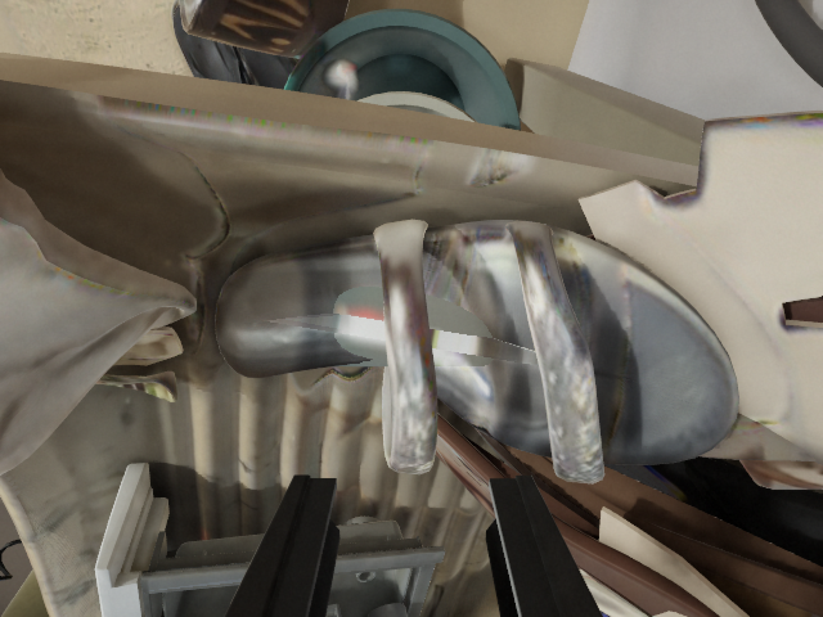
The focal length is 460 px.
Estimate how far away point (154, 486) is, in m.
0.312
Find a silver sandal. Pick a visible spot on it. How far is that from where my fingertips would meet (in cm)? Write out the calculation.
Where the fingertips would meet: pixel (412, 505), depth ≈ 13.6 cm
Silver sandal: pixel (458, 307), depth ≈ 19.3 cm
Forward = object depth - fingertip depth = 19.3 - 13.6 = 5.7 cm
Right of the fingertips ≈ 1.9 cm
Down from the fingertips ≈ -5.8 cm
Straight-line distance = √(forward² + right² + down²) = √(5.7² + 1.9² + (-5.8)²) = 8.4 cm
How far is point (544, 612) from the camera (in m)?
0.093
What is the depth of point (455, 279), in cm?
19.0
